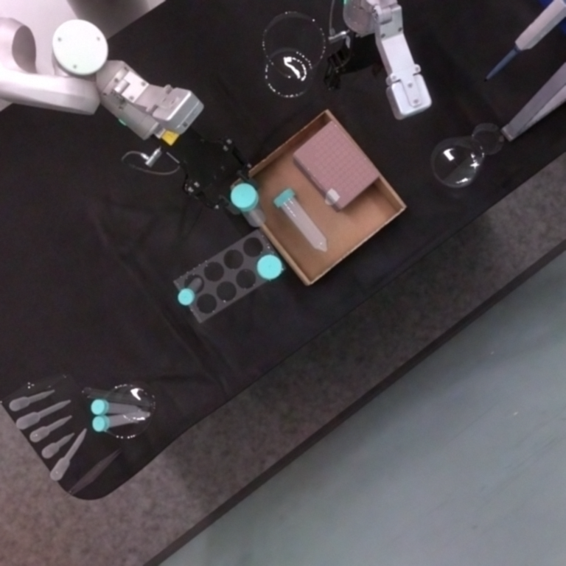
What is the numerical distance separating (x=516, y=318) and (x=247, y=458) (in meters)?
0.81

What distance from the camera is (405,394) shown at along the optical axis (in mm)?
1501

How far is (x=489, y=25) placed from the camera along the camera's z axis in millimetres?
1062

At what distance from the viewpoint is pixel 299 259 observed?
1.02m

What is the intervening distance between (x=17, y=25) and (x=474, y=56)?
2.381ft

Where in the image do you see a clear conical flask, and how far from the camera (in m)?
(452, 161), 0.972 m

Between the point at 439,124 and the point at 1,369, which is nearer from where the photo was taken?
the point at 1,369

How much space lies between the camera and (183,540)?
5.343 feet

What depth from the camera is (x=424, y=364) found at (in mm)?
1645

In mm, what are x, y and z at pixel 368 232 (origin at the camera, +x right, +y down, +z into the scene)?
(142, -84, 1028)

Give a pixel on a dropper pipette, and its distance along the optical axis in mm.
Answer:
(40, 431), 773 mm

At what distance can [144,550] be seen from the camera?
1.69 meters

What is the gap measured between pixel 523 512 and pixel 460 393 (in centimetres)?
53.6

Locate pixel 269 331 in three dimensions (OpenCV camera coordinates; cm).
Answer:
(-2.2, 7.9, 101.0)

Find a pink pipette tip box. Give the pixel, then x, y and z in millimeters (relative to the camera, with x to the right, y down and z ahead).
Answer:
(332, 169), at (78, -177, 973)

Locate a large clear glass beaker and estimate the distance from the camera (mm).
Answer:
(305, 50), 1020 mm

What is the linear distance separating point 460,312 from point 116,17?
3.862 ft

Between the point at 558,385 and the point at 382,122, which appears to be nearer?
the point at 558,385

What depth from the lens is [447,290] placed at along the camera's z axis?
5.859 feet

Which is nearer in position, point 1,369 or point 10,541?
point 1,369

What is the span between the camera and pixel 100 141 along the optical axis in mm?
1011
